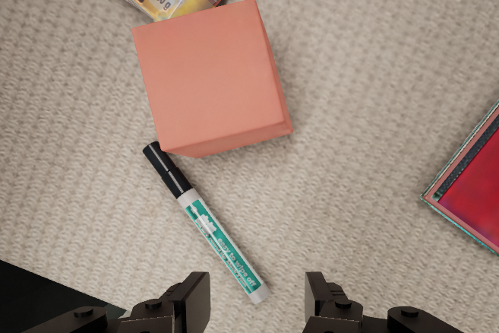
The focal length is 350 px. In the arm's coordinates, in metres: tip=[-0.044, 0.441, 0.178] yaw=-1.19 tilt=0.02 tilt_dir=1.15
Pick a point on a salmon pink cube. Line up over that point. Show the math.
Salmon pink cube: at (229, 74)
Where the gripper would land: (270, 240)
Error right in the image ≈ -0.020 m
Error up in the image ≈ 0.109 m
Image right, in the arm's axes = (cos(yaw), sin(yaw)) = (cos(-1.19), sin(-1.19)) = (0.372, -0.928)
Image up, in the arm's axes = (-sin(yaw), cos(yaw)) = (0.928, 0.372)
Move = error right · image right + error up · image up = -0.020 · (0.372, -0.928) + 0.109 · (0.928, 0.372) = (0.094, 0.059) m
New position = tip + move = (-0.044, 0.441) + (0.094, 0.059) = (0.050, 0.500) m
Distance to move = √(0.094² + 0.059²) = 0.111 m
Lined up already (within 0.02 m)? 0.111 ≥ 0.02, so no
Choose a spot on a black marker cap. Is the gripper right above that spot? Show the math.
Black marker cap: at (171, 180)
Where the gripper would land: (270, 240)
Error right in the image ≈ -0.073 m
Error up in the image ≈ 0.049 m
Image right, in the arm's axes = (cos(yaw), sin(yaw)) = (cos(-1.19), sin(-1.19)) = (0.372, -0.928)
Image up, in the arm's axes = (-sin(yaw), cos(yaw)) = (0.928, 0.372)
Move = error right · image right + error up · image up = -0.073 · (0.372, -0.928) + 0.049 · (0.928, 0.372) = (0.018, 0.086) m
New position = tip + move = (-0.044, 0.441) + (0.018, 0.086) = (-0.026, 0.527) m
Distance to move = √(0.018² + 0.086²) = 0.088 m
Lined up (within 0.02 m)? 0.088 ≥ 0.02, so no
